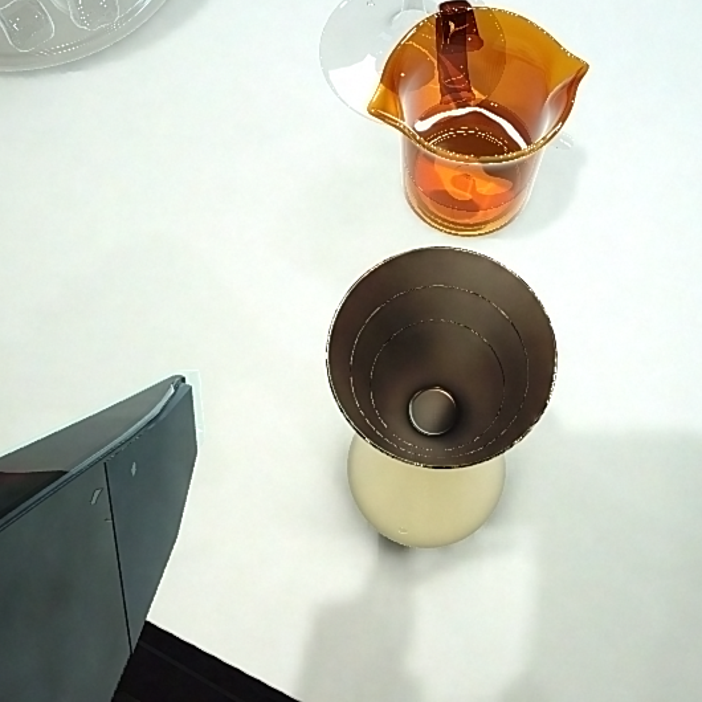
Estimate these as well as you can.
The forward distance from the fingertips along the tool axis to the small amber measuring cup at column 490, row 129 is 19.2 centimeters.
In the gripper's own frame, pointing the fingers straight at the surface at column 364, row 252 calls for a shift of 2.3 centimeters left and 3.5 centimeters down.
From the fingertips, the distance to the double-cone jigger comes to 7.0 centimeters.
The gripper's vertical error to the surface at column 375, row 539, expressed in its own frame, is 10.8 centimeters down.
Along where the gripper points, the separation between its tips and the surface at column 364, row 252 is 17.7 centimeters.
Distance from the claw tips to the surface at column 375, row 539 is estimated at 15.4 centimeters.
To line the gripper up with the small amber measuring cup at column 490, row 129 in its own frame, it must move 0.8 centimeters up.
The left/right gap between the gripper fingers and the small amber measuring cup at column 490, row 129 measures 2.3 centimeters right.
